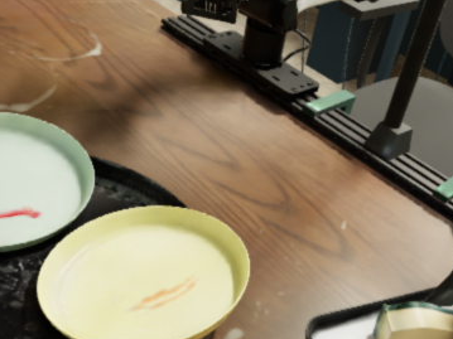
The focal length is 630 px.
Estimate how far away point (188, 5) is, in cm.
69.0
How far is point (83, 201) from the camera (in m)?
0.652
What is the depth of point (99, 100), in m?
0.845
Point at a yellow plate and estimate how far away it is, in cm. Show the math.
Position in the image: (177, 290)
Edge pixels: (39, 302), (248, 260)
Span in the image = √((248 − 39)² + (302 − 260)²) = 213 px
Actual span ≈ 18.5 cm
Distance = focal length × actual span ÷ span in the image = 630 × 18.5 ÷ 213 = 54.7 cm
